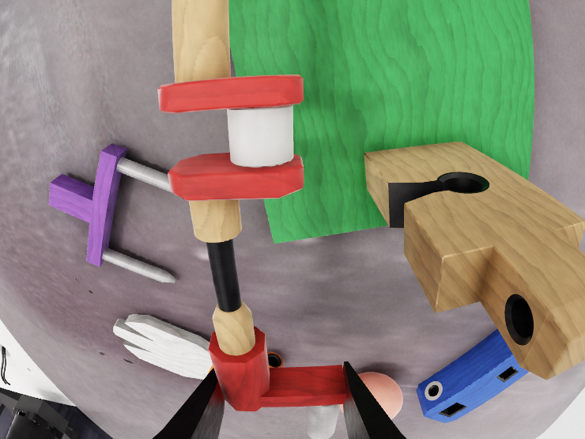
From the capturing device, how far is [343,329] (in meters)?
0.188

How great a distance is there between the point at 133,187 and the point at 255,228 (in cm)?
6.6

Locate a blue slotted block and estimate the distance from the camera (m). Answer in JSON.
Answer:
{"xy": [463, 394], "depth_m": 0.194}

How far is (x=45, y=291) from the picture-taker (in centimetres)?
17.6

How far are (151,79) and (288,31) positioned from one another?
0.064 meters

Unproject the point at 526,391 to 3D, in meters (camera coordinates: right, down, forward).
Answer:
(0.292, 0.215, 0.268)

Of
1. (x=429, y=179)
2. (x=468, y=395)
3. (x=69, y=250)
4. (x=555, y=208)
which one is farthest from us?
(x=468, y=395)

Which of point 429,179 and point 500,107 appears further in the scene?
point 500,107

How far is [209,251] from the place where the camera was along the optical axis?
2.97 inches

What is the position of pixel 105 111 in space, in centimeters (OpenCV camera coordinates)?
(-8.8, -5.1, 12.3)

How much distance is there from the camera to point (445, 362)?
214mm

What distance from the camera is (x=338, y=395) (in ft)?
0.325

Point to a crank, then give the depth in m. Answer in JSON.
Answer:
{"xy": [269, 115], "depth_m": 0.058}

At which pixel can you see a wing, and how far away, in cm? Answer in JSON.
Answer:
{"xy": [192, 356], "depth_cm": 18.6}

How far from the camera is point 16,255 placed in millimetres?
161

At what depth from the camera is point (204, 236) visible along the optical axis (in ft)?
0.230

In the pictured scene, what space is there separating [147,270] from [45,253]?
0.085m

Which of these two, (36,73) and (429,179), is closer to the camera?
(429,179)

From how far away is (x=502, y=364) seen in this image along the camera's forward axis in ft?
0.583

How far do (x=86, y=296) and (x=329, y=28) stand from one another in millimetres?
211
